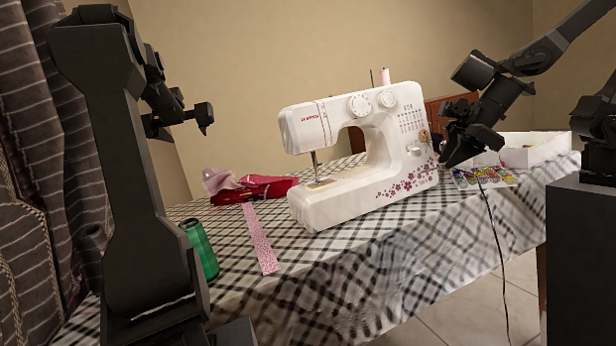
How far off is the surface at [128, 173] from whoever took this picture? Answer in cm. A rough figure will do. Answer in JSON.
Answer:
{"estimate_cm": 27}
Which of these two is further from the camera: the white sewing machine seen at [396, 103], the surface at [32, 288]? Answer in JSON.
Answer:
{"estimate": "white sewing machine seen at [396, 103]"}
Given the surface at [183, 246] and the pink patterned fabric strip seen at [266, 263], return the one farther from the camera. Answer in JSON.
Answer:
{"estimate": "pink patterned fabric strip seen at [266, 263]"}
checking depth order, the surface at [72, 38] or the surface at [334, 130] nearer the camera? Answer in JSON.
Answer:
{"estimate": "surface at [72, 38]"}
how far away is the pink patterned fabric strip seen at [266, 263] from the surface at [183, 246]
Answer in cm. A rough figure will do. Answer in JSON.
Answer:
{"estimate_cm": 23}
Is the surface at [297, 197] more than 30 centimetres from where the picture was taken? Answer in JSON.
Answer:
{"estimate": true}
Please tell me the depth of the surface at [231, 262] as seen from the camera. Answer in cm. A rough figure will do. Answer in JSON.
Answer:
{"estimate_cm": 52}
